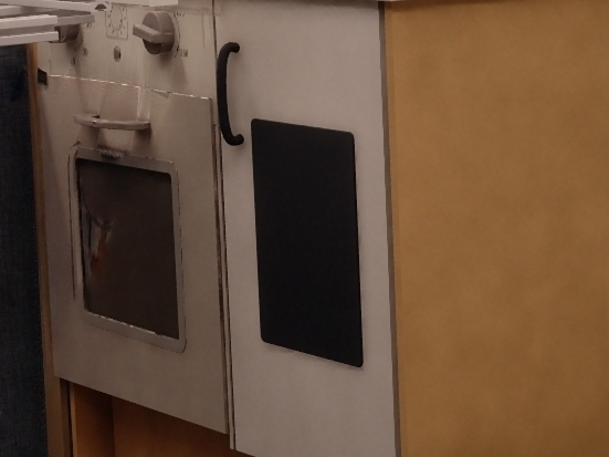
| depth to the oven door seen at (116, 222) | 8.8 ft |
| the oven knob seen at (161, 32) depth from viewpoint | 8.3 ft |
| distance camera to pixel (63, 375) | 9.2 ft |
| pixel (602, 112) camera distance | 7.8 ft |
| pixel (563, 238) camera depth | 7.7 ft |
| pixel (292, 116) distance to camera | 7.8 ft |
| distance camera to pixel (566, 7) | 7.7 ft |
